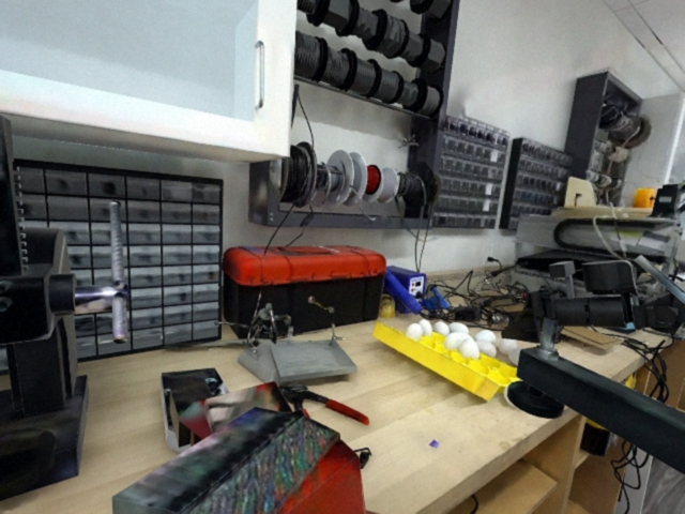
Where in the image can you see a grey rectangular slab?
[309, 365]

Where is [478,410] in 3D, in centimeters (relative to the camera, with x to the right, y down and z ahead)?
(25.6, 28.8, 60.8)

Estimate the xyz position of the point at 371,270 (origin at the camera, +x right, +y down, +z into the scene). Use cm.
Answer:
(8.9, 4.1, 98.5)

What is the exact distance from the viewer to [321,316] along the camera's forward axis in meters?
0.92

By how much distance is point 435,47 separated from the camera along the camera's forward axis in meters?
1.09

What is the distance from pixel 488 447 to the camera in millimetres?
515

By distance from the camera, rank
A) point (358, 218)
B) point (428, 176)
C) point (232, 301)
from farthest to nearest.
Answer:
point (428, 176), point (358, 218), point (232, 301)

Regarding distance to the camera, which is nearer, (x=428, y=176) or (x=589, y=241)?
(x=428, y=176)

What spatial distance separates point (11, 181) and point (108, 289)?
0.14 m

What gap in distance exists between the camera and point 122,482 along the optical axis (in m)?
0.41

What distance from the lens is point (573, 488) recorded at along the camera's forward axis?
53.27 inches

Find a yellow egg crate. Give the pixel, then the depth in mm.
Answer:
(497, 376), 697 mm

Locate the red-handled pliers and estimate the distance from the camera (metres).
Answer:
[287,391], 0.600 metres

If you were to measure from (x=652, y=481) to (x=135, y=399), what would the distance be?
95.59 inches

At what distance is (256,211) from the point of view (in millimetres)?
932

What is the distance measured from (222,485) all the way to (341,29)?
108.5 centimetres

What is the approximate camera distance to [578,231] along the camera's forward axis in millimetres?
1478

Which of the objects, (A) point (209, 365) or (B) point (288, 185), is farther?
(B) point (288, 185)

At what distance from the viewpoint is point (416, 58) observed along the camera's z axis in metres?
1.09

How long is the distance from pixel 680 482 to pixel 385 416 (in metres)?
2.19
